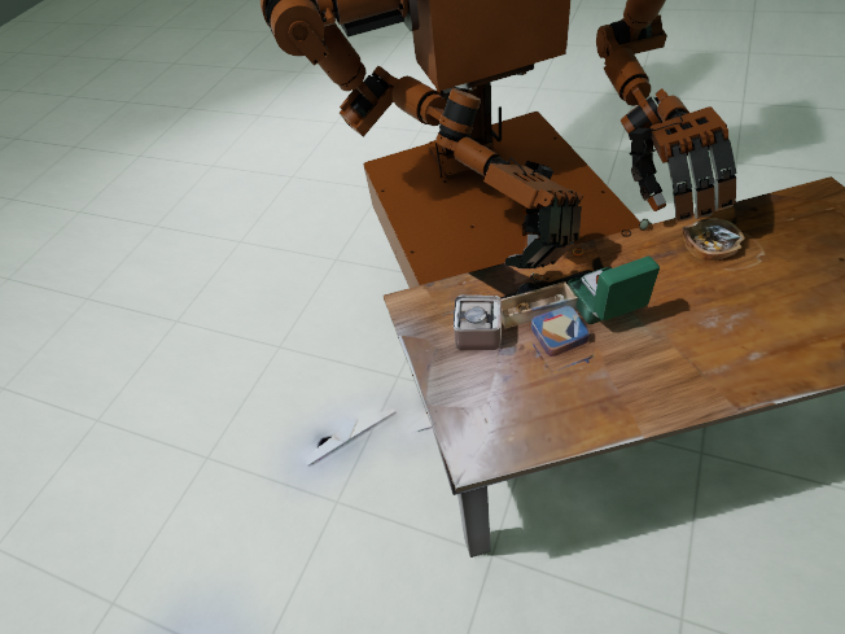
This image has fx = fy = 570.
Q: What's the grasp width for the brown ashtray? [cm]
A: 11 cm
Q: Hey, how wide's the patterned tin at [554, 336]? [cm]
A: 9 cm
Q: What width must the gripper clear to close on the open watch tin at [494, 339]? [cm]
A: 9 cm
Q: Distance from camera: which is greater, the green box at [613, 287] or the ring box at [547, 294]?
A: the ring box
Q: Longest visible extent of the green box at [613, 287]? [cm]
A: 16 cm
